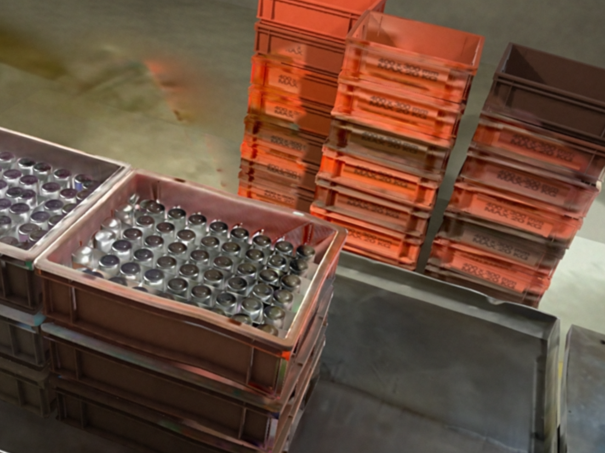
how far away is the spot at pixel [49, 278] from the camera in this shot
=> about 39.4in
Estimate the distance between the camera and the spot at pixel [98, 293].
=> about 38.9in
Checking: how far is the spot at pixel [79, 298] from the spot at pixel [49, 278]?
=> about 2.2in
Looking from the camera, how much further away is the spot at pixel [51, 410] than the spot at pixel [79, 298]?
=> about 7.3in
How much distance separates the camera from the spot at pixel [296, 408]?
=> about 45.8in
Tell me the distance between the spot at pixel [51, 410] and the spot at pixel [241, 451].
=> about 14.7in
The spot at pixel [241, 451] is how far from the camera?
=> about 42.5in
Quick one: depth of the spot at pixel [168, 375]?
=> about 40.5in
